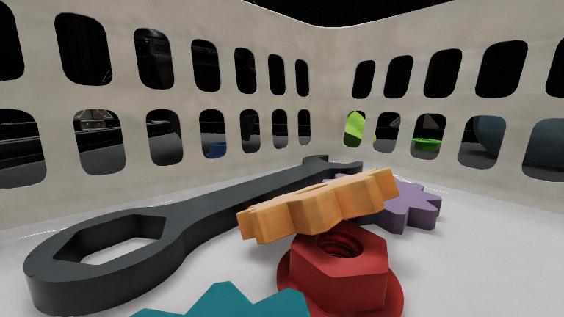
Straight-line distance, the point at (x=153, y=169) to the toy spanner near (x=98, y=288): 0.066 m.
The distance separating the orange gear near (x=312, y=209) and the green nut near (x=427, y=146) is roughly 0.291 m.
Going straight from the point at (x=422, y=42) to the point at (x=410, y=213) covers 0.112 m.
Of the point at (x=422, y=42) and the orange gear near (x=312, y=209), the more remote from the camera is the point at (x=422, y=42).
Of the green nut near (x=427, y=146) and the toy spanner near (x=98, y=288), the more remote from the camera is the green nut.
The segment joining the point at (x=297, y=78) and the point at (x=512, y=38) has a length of 0.305 m.
